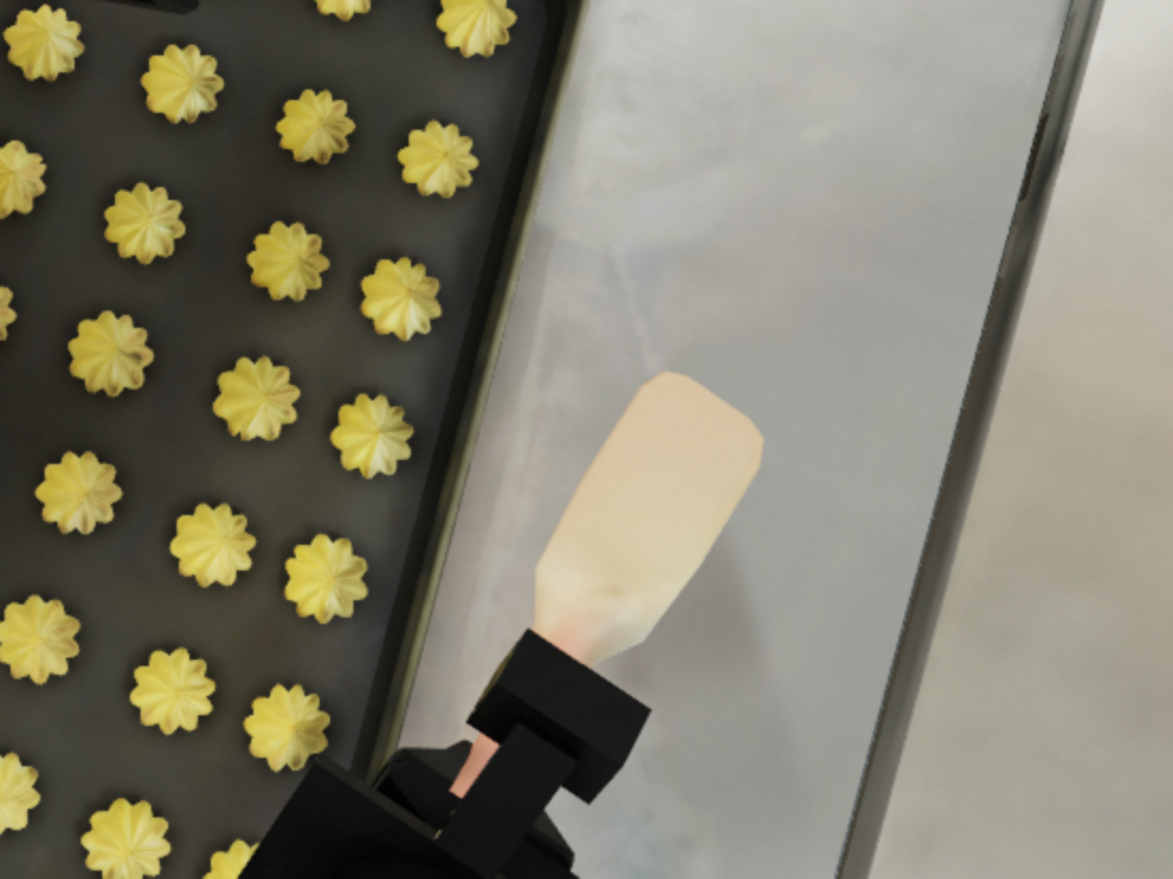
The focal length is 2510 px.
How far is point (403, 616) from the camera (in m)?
1.040
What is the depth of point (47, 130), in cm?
106.9
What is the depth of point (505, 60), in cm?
110.2
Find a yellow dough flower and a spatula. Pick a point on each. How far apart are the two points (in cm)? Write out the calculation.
Yellow dough flower: pixel (137, 220), depth ≈ 104.5 cm
Spatula: pixel (663, 524), depth ≈ 84.7 cm
Offset across the image ≈ 22.9 cm
Depth offset = 104.5 - 84.7 = 19.8 cm
Distance = sqrt(offset across the image^2 + depth offset^2) = sqrt(22.9^2 + 19.8^2) = 30.3 cm
